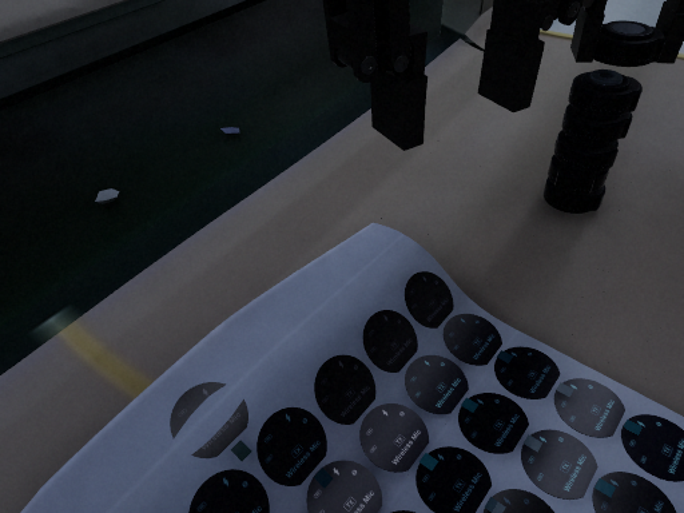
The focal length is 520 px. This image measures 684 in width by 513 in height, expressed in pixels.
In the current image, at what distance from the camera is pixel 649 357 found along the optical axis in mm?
215

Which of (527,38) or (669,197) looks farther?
(669,197)

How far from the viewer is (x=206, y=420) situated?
6.74 inches

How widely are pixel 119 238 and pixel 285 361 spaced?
0.540ft

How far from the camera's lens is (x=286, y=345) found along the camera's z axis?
0.630 feet

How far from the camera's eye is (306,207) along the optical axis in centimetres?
30.1

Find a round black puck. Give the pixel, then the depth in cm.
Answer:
[645,46], 22.7 cm

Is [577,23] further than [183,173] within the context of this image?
No

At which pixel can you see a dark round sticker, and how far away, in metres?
(219, 445), 0.168 metres

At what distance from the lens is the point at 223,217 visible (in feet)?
0.955

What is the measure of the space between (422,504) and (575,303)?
0.394 feet

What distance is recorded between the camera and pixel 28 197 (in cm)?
33.8

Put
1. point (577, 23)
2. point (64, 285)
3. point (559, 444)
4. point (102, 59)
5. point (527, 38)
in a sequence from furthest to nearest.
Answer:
1. point (102, 59)
2. point (64, 285)
3. point (577, 23)
4. point (559, 444)
5. point (527, 38)

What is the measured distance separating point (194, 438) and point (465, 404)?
0.098m

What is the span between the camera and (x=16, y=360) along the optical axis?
0.753ft

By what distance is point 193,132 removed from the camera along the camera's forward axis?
0.392m

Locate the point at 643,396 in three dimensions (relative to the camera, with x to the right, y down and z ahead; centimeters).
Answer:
(11.5, 5.3, 19.8)

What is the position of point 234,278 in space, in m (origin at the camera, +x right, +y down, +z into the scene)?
(-0.054, 0.011, 0.260)

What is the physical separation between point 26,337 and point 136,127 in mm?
214
